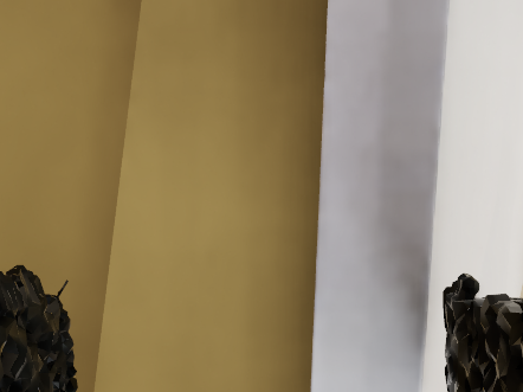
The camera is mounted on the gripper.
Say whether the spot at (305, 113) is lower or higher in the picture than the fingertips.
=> Higher.
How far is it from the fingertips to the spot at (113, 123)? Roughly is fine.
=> Approx. 9 cm.
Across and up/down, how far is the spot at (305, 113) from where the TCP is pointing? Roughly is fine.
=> Right: 0 cm / up: 2 cm.
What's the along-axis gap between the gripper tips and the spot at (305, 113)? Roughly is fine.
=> Approx. 5 cm.
